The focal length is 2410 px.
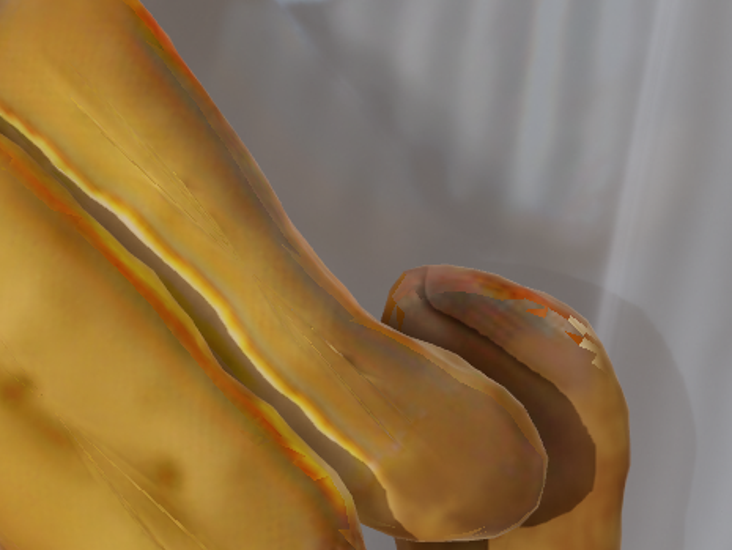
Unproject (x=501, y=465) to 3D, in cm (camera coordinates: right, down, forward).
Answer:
(2.2, 3.1, 39.3)

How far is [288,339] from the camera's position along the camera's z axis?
0.386 meters

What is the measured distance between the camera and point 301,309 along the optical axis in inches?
15.22

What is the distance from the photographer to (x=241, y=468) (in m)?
0.374

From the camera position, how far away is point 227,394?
37.7 cm

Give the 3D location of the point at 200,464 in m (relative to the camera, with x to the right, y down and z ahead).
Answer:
(-0.025, 0.029, 0.372)

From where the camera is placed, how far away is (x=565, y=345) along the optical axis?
41.3 centimetres

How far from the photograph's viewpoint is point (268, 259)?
0.387m

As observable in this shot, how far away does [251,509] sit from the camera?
1.226 feet

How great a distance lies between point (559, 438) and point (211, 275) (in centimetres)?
6.9

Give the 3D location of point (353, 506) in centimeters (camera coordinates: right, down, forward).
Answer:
(-0.2, 3.6, 38.3)

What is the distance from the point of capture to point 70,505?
0.370 meters

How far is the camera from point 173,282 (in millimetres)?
386
